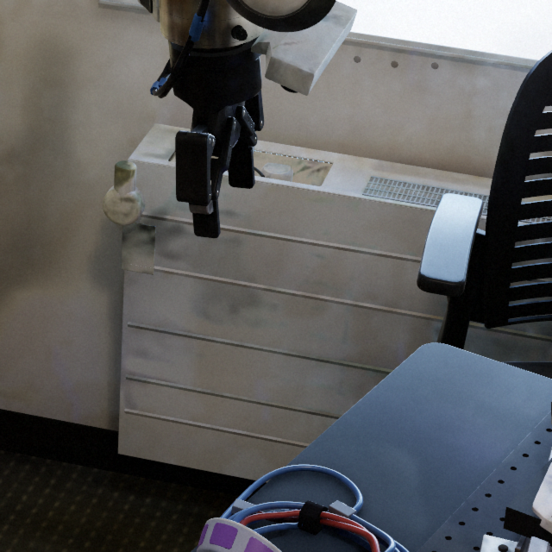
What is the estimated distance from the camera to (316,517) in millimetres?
1731

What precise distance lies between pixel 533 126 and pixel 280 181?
401mm

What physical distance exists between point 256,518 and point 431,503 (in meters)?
0.16

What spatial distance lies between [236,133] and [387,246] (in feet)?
2.87

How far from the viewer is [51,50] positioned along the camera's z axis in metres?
2.75

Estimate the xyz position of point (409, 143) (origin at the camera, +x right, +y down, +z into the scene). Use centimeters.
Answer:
(17.0, -16.8, 268.6)

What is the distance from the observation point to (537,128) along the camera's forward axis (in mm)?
2350

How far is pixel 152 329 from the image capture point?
2.76 metres

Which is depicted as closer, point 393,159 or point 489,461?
point 489,461

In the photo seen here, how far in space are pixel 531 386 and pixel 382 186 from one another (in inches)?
27.68

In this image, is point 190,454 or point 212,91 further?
point 190,454

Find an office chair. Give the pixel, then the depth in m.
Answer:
[478, 280], 2.403 m

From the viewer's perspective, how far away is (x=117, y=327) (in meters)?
2.92

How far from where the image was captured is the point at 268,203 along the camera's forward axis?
2640mm

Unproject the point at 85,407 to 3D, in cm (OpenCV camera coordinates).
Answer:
(-26.9, 18.6, 298.9)

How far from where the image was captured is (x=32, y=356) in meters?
2.97

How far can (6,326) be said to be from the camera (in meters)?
2.96

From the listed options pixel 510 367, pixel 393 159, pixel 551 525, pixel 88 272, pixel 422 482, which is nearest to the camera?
pixel 551 525
